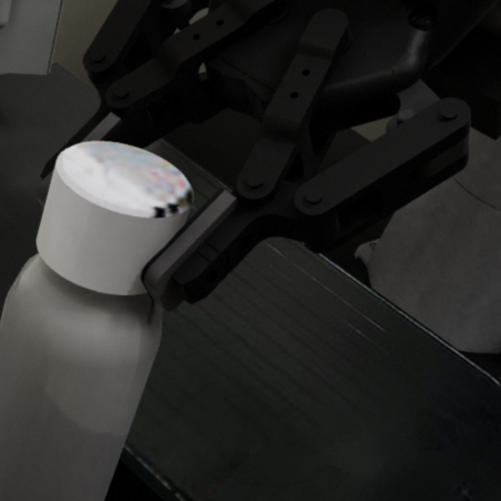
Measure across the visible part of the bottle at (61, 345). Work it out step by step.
Physical size ≈ 5.2 cm
Endpoints: (0, 323), (148, 376)
Size in pixels = sqrt((148 - 0)^2 + (376 - 323)^2) = 157 px
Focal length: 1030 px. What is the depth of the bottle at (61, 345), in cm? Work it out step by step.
Depth = focal length * physical size / size in pixels = 1030 * 5.2 / 157 = 34.1 cm
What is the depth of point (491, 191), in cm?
84.0
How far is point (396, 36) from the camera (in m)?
0.33
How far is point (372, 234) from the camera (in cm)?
107.2
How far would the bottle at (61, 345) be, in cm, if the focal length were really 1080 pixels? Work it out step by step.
Depth = focal length * physical size / size in pixels = 1080 * 5.2 / 157 = 35.8 cm
